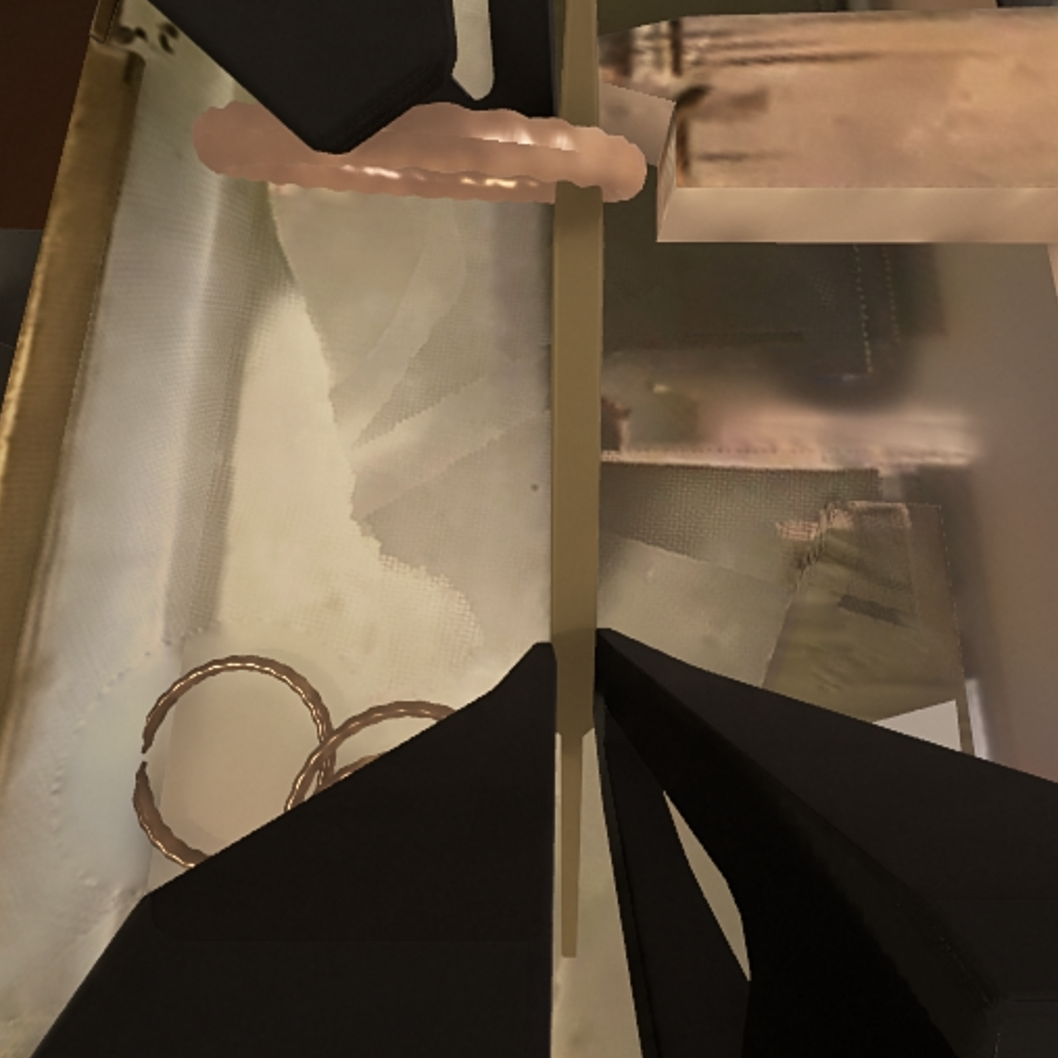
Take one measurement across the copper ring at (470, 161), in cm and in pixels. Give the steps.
Physical size ≈ 4.7 cm
Edge pixels: (192, 133), (644, 164)
Size in pixels = sqrt((644 - 192)^2 + (164 - 133)^2) = 453 px
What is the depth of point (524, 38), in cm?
9.0
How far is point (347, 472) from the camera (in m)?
0.176
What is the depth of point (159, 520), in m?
0.161
